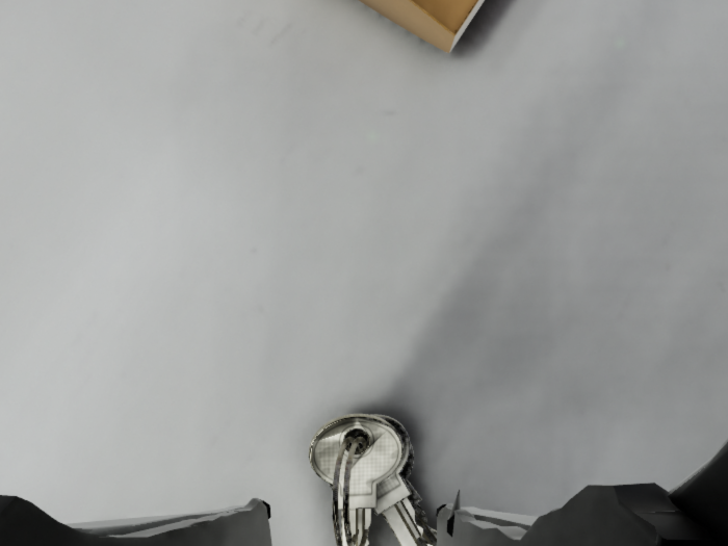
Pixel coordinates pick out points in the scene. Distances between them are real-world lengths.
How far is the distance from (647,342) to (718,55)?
0.067 metres

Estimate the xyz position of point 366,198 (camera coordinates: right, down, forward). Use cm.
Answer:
(0.1, -1.7, 14.1)

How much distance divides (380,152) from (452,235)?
0.083 feet

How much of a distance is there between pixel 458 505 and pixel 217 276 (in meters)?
0.077

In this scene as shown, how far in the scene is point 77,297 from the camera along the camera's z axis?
14.2cm

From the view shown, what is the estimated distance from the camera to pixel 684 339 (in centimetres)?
14.0

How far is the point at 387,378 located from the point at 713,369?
0.246ft

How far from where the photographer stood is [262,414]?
14.1 cm

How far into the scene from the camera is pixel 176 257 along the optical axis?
0.466ft

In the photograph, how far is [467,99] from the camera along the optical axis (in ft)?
0.464

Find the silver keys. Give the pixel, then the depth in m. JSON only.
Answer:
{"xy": [348, 474], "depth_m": 0.119}

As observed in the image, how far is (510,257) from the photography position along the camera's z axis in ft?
0.462

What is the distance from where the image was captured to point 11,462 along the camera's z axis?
0.466 ft

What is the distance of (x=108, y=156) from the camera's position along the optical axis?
142 millimetres

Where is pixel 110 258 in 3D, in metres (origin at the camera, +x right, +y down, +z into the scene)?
(-0.058, -0.003, 0.142)
